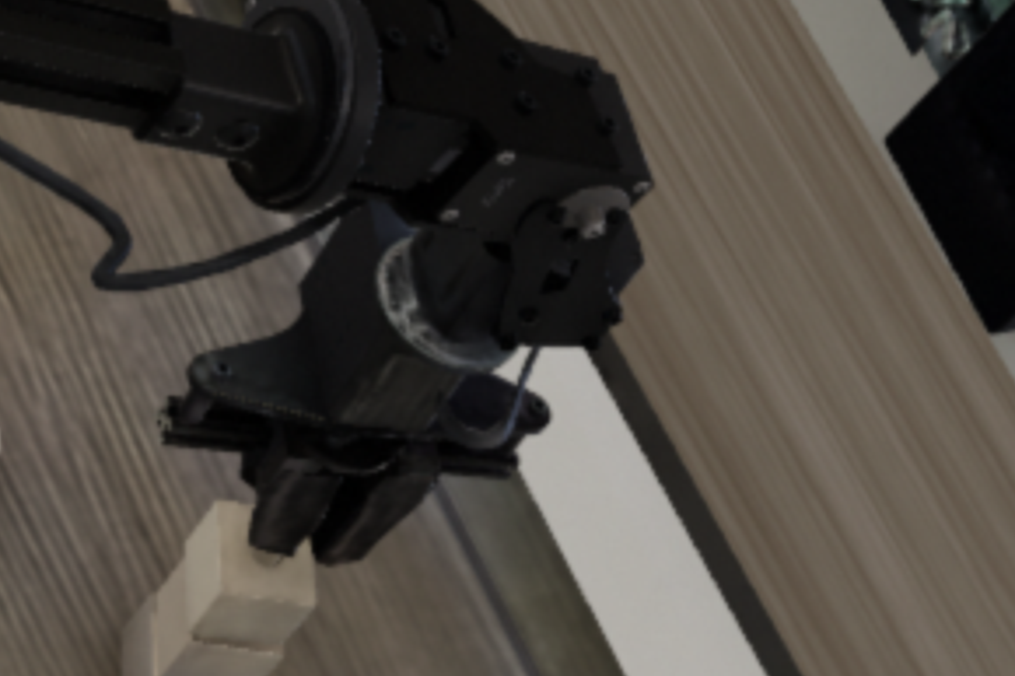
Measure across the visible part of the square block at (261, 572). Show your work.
Physical span ≈ 3.8 cm
Edges: (185, 572), (315, 572)
Apparent span = 315 − 185 = 130 px
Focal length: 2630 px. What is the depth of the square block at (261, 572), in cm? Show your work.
Distance from the camera = focal length × physical span ÷ apparent span = 2630 × 3.8 ÷ 130 = 76.9 cm
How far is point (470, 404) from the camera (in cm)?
70.5
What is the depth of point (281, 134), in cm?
54.8
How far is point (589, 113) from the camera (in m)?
0.598
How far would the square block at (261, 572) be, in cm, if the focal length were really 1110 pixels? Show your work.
Distance from the camera = focal length × physical span ÷ apparent span = 1110 × 3.8 ÷ 130 = 32.4 cm
